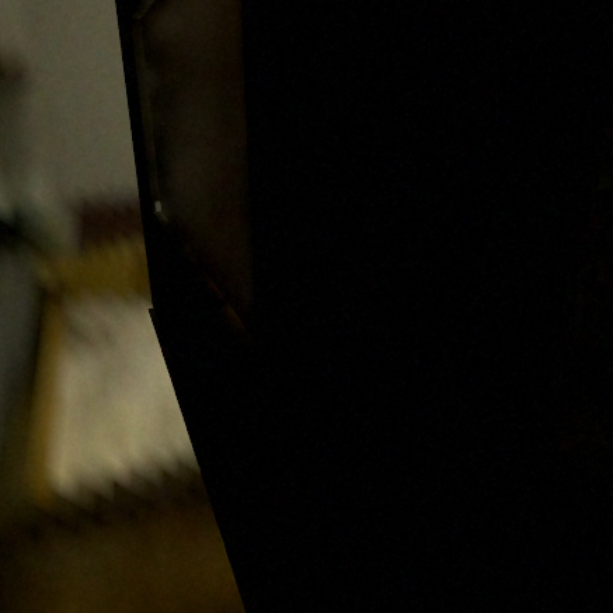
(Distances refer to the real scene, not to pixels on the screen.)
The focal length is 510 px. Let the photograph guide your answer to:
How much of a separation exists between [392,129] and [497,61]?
0.29 meters

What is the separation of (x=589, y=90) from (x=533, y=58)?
0.20m

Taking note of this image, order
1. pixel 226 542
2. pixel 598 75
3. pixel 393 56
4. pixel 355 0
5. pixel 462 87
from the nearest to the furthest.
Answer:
pixel 355 0 → pixel 393 56 → pixel 462 87 → pixel 598 75 → pixel 226 542

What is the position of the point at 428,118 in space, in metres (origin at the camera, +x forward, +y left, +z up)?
(1.123, -0.263, 0.411)

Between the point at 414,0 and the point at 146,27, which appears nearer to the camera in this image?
the point at 414,0

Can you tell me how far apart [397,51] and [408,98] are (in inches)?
3.84

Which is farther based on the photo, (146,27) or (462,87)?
(146,27)

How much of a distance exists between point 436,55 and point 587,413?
1.10m

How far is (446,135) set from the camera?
1.16 meters

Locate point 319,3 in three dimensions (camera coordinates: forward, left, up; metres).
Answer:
(0.947, -0.022, 0.568)

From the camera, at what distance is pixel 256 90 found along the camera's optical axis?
42.39 inches

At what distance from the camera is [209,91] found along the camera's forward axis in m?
1.70

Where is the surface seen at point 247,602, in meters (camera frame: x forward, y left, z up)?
(1.977, 0.230, -1.123)

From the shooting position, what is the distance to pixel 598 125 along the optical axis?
1317 millimetres

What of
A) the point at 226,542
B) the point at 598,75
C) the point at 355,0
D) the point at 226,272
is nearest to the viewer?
the point at 355,0

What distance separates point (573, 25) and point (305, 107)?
678mm

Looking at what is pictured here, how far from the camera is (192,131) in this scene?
81.22 inches

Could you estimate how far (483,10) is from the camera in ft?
3.55

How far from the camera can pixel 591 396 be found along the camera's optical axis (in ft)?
5.01

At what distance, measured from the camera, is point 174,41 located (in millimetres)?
2138

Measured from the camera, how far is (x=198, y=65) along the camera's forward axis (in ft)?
5.89

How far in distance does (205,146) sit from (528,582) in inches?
77.50

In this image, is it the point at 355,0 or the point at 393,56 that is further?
the point at 393,56
